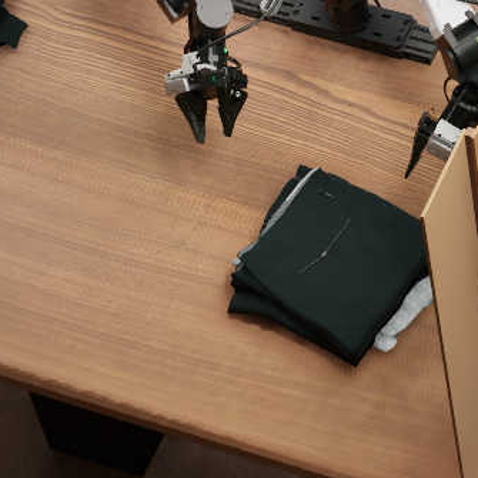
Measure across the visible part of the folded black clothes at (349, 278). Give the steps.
True size ≈ 25.0 cm
Opposite edges: (259, 233), (402, 304)
Size in pixels = sqrt((402 - 259)^2 + (304 - 233)^2) = 160 px
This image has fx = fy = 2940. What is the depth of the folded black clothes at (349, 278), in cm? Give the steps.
Depth = focal length * true size / size in pixels = 2940 * 25.0 / 160 = 459.4 cm
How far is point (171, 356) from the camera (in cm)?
451.4
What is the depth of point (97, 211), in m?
4.68
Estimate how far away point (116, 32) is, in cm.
489.2
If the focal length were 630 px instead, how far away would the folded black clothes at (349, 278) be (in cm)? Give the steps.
Depth = focal length * true size / size in pixels = 630 * 25.0 / 160 = 98.4 cm
